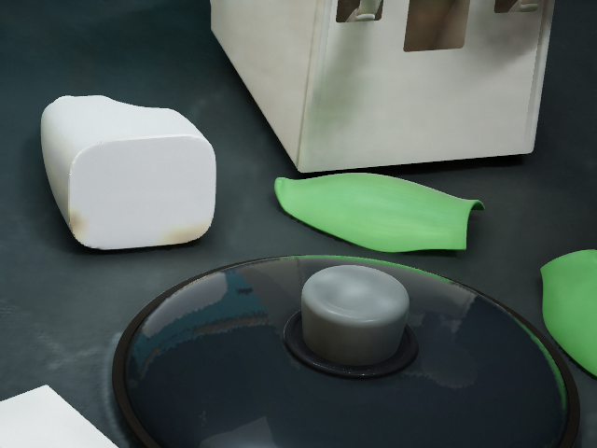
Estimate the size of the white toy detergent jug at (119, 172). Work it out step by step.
True span ≈ 4.8 cm
Endpoints: (46, 172), (216, 172)
Span in the image = 216 - 46 = 170 px
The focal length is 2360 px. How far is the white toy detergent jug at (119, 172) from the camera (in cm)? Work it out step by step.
Distance = focal length · true span / span in the image = 2360 · 4.8 / 170 = 66.6 cm
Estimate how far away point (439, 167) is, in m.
0.70
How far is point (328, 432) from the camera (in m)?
0.56
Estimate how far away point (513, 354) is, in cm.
59.8
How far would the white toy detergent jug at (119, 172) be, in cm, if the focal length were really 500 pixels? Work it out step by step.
Distance = focal length · true span / span in the image = 500 · 4.8 / 170 = 14.1 cm
